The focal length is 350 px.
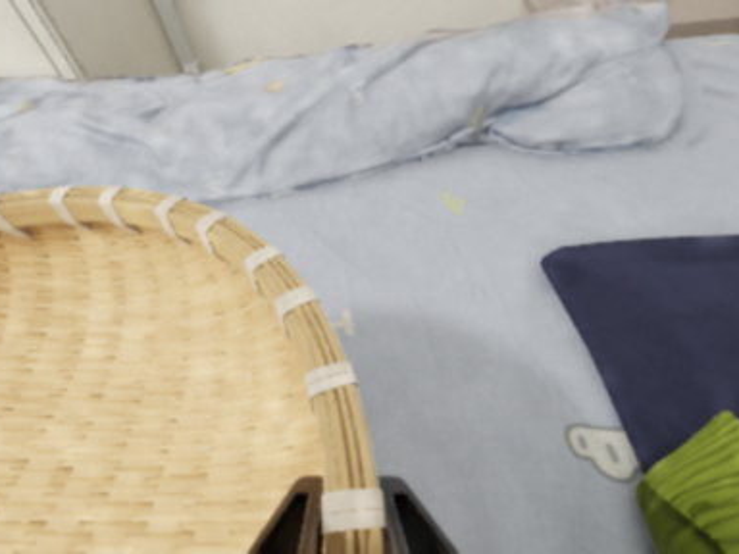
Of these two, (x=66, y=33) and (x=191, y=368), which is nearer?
(x=191, y=368)

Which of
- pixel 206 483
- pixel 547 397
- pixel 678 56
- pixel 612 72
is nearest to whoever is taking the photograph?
pixel 206 483

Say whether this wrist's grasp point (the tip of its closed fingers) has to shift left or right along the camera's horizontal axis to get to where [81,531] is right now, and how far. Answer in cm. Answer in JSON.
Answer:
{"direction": "left", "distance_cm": 10.2}

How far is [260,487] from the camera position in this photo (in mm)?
124

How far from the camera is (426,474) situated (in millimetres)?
244

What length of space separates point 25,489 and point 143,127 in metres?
0.58

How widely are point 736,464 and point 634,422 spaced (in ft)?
0.23

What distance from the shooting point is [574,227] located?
39.4 cm

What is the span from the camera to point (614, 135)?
1.557 feet

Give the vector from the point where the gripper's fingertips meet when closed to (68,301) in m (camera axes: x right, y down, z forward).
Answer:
(-0.154, -0.045, 0.081)

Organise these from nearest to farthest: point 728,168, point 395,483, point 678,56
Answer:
point 395,483, point 728,168, point 678,56

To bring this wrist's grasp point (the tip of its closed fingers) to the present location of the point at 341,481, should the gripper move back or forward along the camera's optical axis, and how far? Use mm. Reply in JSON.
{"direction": "back", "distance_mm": 19}

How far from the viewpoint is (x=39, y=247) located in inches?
6.58

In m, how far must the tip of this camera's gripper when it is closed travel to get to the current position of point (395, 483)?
0.01

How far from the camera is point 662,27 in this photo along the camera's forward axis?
0.59 meters

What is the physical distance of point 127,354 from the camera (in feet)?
0.55

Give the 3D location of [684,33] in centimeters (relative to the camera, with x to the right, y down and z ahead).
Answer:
(67.8, -52.9, 82.1)

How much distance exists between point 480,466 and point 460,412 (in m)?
0.04

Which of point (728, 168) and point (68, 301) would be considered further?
point (728, 168)

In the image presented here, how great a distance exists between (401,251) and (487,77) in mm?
313

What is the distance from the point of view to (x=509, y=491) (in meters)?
0.23

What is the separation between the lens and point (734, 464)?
184 mm

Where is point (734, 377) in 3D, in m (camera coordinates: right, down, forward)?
(0.253, 0.071, 0.267)

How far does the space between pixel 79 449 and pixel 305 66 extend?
0.63 metres

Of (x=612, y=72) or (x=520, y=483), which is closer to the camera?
(x=520, y=483)

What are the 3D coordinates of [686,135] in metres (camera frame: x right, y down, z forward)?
(0.411, -0.185, 0.494)

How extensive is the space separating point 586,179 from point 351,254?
0.30 m
